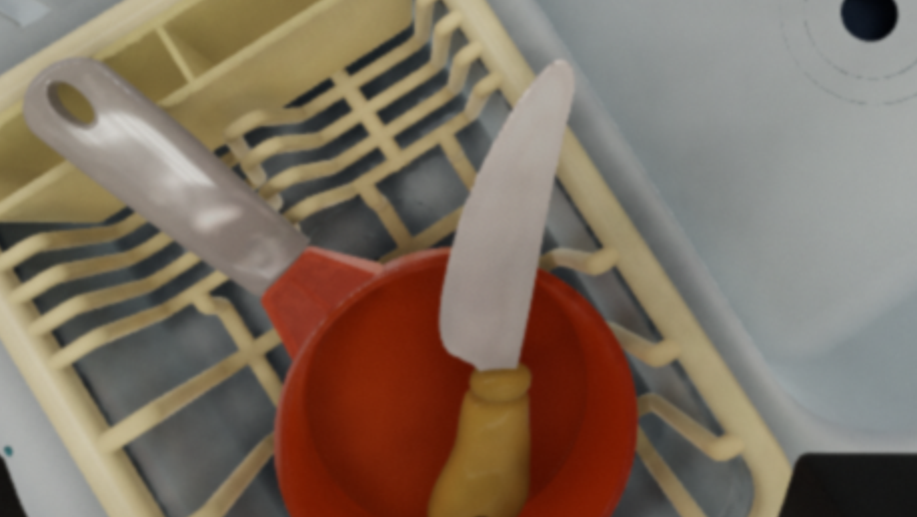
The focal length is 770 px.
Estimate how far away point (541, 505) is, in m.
0.216
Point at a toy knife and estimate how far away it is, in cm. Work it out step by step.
Pixel: (477, 269)
Endpoints: (442, 296), (530, 306)
Size in the image = √((530 − 442)² + (306 − 296)²) = 89 px
Real size ≈ 2.2 cm
Depth = focal length × real size ÷ size in the image = 770 × 2.2 ÷ 89 = 19.0 cm
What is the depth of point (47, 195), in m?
0.177
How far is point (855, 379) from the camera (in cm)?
21.5
